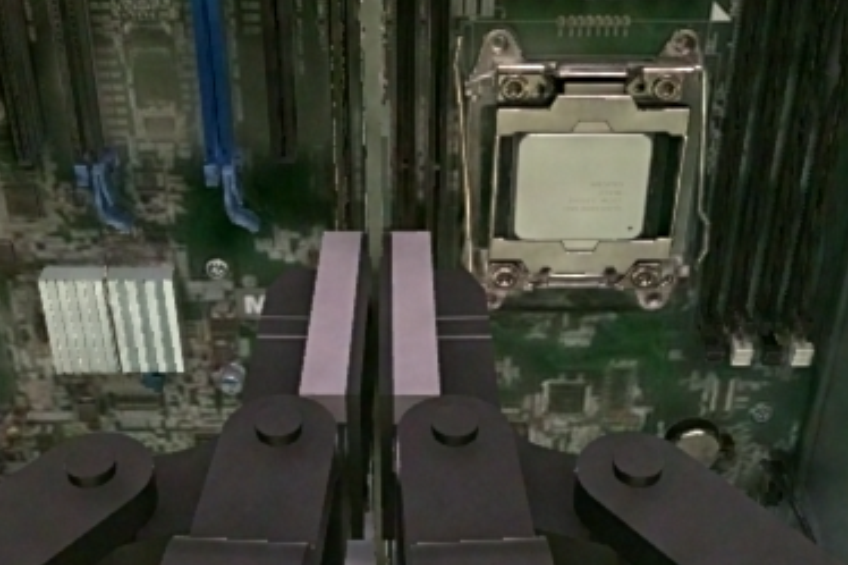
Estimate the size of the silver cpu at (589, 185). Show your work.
Real size ~ 4.4 cm
Endpoints: (510, 180), (647, 190)
Size in the image = sqrt((647 - 510)**2 + (190 - 180)**2) = 137 px
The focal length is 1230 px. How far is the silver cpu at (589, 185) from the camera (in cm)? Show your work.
Depth = focal length * real size / size in the image = 1230 * 4.4 / 137 = 39.5 cm
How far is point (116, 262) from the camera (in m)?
0.41
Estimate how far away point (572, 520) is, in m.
0.12
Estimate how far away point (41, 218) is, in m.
0.41
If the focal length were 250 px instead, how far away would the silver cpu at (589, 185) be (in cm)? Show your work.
Depth = focal length * real size / size in the image = 250 * 4.4 / 137 = 8.0 cm
